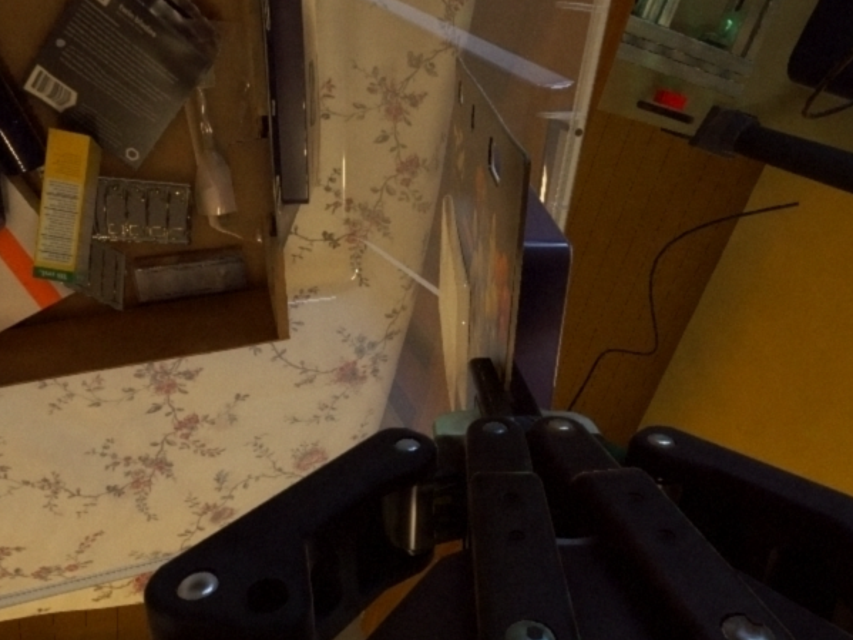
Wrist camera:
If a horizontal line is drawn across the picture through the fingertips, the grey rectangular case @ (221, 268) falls above it.
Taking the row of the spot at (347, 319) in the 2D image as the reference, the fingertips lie below it.
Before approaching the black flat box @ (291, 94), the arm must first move 8.6 centimeters to the left and 7.7 centimeters up.
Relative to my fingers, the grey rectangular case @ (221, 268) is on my left.
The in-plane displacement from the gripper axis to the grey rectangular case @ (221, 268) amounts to 16.7 centimeters to the left and 6.5 centimeters down.
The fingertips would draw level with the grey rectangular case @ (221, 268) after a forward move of 39.0 centimeters.
